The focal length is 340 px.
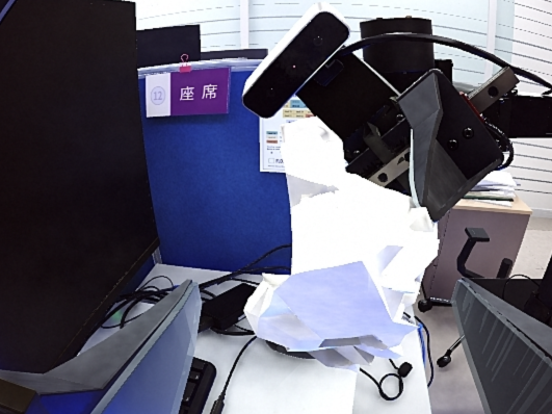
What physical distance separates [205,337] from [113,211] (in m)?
0.256

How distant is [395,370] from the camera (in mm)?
501

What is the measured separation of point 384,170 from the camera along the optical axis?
18.8 cm

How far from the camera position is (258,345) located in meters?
0.504

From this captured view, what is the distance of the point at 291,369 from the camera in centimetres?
45.9

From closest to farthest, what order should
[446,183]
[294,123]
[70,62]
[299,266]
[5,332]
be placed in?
1. [299,266]
2. [294,123]
3. [446,183]
4. [5,332]
5. [70,62]

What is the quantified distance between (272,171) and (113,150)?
12.97 inches

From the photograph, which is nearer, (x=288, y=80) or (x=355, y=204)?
(x=355, y=204)

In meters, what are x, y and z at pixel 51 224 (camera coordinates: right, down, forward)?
(-0.220, 0.015, 0.286)

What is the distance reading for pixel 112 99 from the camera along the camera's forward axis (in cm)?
36.3

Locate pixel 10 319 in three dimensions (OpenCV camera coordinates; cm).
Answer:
(-23.6, 9.7, 22.9)

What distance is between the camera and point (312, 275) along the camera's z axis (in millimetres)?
78

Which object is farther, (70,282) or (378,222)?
(70,282)

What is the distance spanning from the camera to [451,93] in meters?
0.143

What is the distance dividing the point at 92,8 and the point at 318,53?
11.21 inches

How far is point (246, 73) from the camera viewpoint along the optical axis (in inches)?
22.92

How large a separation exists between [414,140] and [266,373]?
419mm
